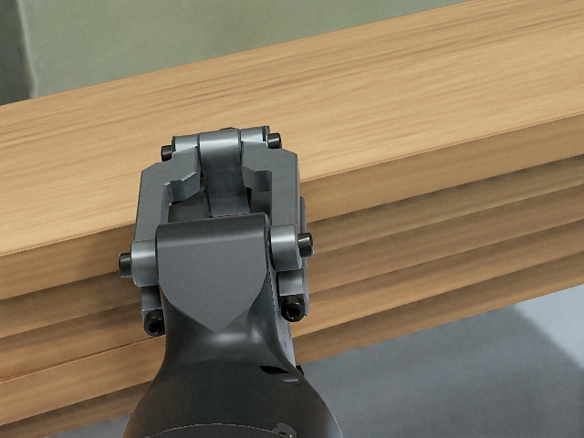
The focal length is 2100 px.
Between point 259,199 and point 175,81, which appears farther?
point 175,81

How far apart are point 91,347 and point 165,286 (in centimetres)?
8.2

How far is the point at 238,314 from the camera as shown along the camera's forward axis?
443 mm

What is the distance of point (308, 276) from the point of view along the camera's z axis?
1.773 ft

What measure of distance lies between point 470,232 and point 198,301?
0.129m

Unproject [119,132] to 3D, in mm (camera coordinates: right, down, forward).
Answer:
(-48, -24, 580)

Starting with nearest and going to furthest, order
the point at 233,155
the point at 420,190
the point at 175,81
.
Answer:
the point at 233,155 < the point at 420,190 < the point at 175,81

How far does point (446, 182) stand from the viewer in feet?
1.757

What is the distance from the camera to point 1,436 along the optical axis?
0.531 meters

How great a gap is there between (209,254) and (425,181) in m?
0.101

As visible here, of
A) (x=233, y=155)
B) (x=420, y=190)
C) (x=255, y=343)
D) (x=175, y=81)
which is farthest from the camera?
(x=175, y=81)

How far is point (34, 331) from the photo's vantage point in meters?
0.517

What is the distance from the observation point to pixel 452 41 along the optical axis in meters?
0.621

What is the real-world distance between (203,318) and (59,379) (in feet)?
0.294

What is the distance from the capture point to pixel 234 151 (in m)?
0.489

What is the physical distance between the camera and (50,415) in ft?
1.754

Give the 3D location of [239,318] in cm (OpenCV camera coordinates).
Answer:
(-1.1, 2.1, 44.3)

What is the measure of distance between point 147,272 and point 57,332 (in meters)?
0.074

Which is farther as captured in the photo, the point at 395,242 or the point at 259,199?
the point at 395,242

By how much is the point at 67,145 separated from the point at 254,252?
141 mm

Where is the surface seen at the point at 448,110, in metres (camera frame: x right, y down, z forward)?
(0.042, -0.029, 0.560)

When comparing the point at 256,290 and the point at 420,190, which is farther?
the point at 420,190

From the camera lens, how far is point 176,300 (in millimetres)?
445
